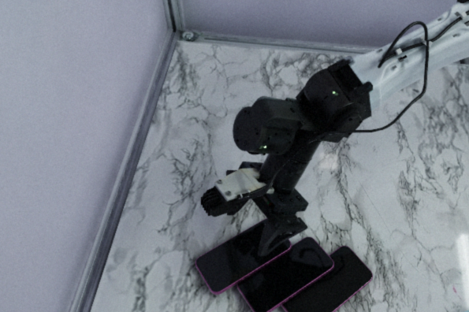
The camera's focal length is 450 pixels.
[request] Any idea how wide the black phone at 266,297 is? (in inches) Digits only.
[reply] 2.6
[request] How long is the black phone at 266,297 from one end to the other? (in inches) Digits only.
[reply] 5.8
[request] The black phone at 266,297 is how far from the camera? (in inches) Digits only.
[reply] 26.4
